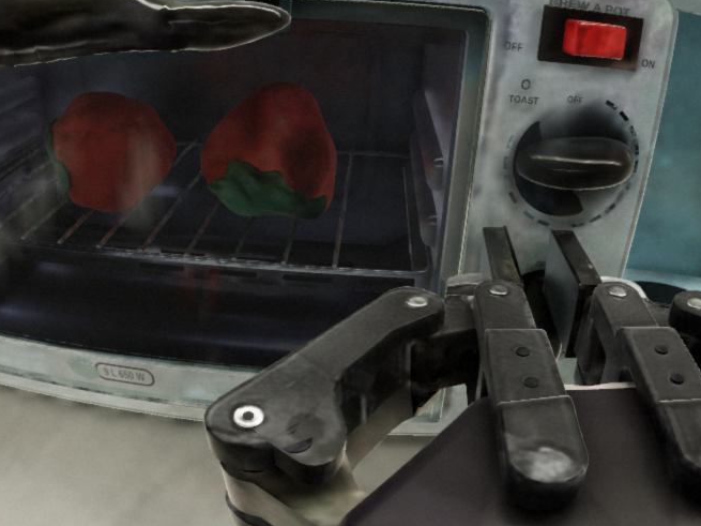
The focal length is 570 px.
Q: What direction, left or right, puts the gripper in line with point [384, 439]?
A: left
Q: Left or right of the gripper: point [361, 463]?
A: left
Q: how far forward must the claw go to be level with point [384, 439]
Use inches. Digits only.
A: 1.4
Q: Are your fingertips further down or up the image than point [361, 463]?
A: up
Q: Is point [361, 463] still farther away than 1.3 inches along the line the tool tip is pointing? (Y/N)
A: N
